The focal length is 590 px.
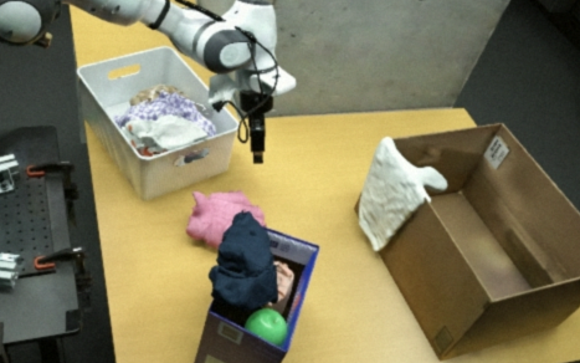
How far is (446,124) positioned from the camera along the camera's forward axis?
1.994 m

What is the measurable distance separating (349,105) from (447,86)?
13.49 inches

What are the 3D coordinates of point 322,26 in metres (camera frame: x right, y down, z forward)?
(0.086, -0.420, 1.640)

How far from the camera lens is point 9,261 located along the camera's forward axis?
1.145 meters

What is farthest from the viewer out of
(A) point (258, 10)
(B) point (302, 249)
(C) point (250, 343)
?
(B) point (302, 249)

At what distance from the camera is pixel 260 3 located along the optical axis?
1.152 metres

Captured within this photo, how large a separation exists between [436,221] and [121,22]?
0.767m

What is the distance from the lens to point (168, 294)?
4.349 ft

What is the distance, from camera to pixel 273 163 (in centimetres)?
169.4

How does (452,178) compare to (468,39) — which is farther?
(468,39)

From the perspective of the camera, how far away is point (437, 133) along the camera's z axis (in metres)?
1.511

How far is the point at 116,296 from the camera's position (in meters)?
1.291

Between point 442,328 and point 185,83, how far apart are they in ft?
3.099

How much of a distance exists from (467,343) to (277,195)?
0.604 m

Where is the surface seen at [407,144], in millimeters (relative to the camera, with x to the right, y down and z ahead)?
(291, -90, 1498)

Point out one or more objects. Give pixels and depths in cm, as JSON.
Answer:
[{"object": "blue snack box", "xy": [249, 352], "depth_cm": 109.6}, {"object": "brown cardboard box", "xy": [502, 211], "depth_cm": 163.2}, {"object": "dark blue cloth", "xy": [236, 291], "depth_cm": 104.4}, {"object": "white cloth", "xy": [390, 170], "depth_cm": 141.3}, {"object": "white basket", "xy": [103, 101], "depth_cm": 167.0}]

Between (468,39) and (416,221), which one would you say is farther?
(468,39)

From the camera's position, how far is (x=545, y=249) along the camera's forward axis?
1510mm
